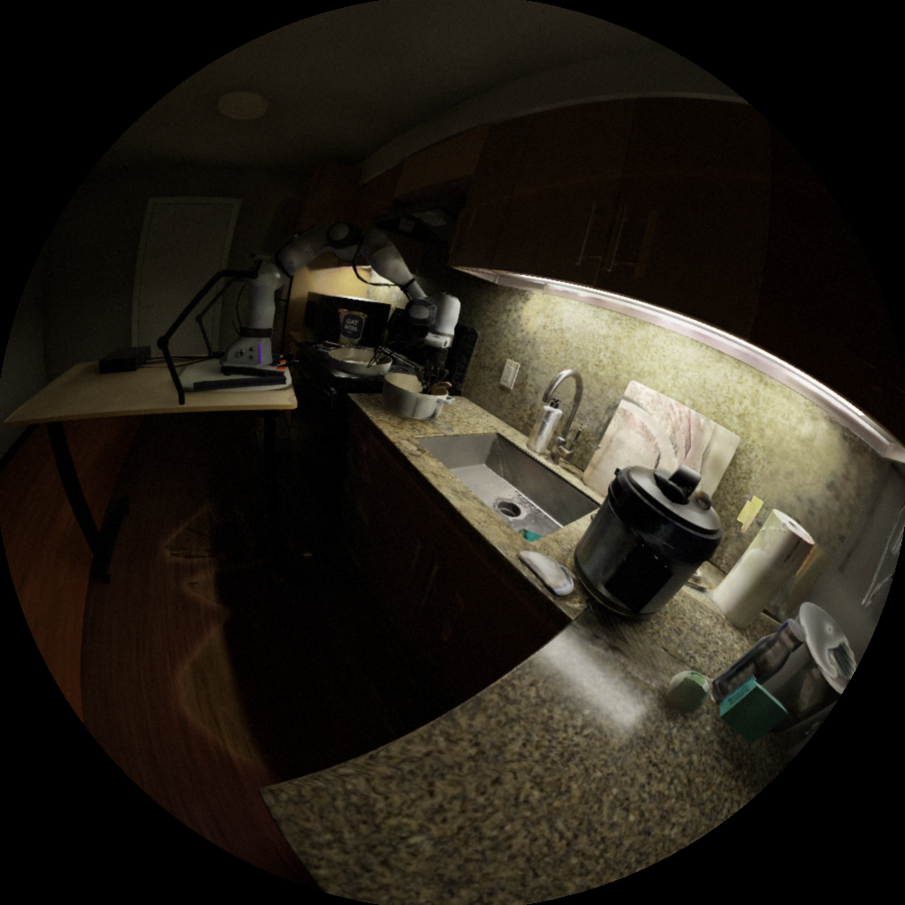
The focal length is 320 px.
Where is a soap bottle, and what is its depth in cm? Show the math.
Position in the image: (544, 424)
Edges: (533, 452), (557, 398)
Apparent size = √((557 - 533)² + (452 - 398)²) = 59 px
True size ≈ 21.4 cm
Depth = focal length × true size / apparent size = 320 × 21.4 / 59 = 116.1 cm
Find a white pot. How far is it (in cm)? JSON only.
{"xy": [402, 386], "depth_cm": 125.2}
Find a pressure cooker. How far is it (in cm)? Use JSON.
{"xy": [633, 553], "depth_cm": 45.1}
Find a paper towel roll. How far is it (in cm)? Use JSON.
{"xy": [757, 574], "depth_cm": 45.5}
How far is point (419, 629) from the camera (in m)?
0.971
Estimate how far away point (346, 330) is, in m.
1.806
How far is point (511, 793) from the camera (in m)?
0.202
